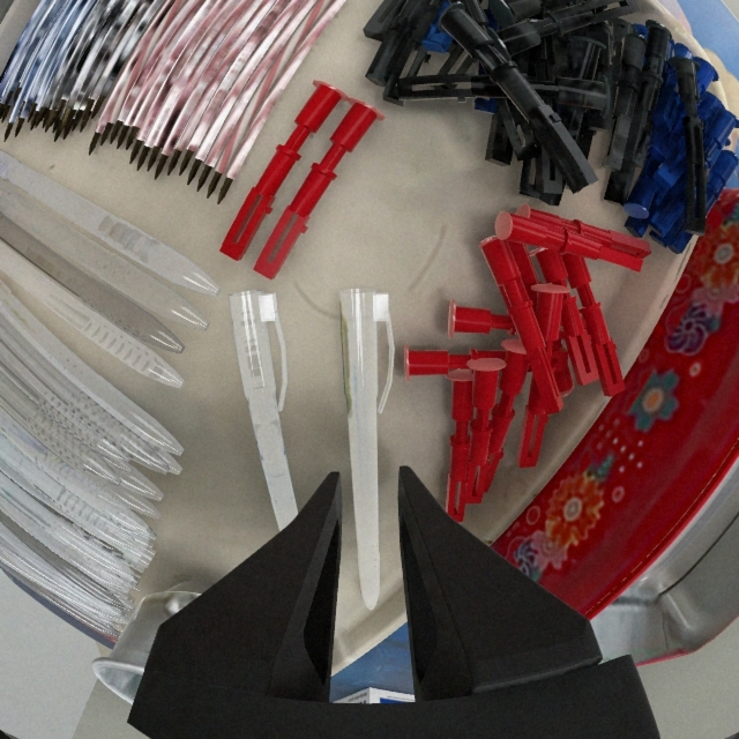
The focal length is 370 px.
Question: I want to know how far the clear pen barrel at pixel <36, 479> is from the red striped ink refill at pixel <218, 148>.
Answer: Roughly 13.9 centimeters.

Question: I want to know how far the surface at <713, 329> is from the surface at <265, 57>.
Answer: Roughly 14.8 centimeters.

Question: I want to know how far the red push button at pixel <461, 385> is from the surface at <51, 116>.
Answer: Roughly 16.2 centimeters.

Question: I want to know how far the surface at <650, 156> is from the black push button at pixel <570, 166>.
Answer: Roughly 4.8 centimeters.

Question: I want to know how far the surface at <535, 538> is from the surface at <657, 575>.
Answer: Roughly 15.2 centimeters.

